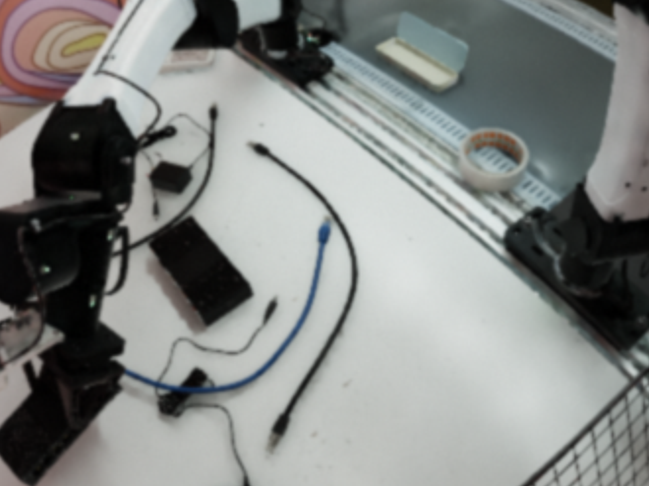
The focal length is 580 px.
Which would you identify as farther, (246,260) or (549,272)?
(246,260)

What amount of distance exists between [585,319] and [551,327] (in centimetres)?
4.6

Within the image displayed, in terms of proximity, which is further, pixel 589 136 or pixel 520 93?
pixel 520 93

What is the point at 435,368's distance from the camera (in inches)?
23.21

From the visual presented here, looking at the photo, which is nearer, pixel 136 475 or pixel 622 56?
pixel 622 56

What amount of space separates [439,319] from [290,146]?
0.341m

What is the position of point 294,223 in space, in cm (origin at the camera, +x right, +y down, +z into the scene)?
(-3.8, -2.5, 73.1)

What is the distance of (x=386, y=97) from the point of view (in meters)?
0.862

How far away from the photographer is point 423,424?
0.554 meters

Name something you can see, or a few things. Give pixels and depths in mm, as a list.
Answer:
- pale case (425,65): 905 mm
- black network switch (28,441): 490 mm

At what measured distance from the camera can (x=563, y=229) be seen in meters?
0.563

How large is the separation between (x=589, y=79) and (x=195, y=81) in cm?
65.1

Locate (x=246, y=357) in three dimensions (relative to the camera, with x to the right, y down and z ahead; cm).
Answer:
(-8.5, 12.4, 62.3)

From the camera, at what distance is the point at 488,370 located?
58.1 centimetres

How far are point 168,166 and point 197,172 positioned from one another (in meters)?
0.044

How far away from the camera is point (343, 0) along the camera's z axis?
106.9 cm

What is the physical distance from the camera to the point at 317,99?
0.897 metres

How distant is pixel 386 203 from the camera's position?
733mm
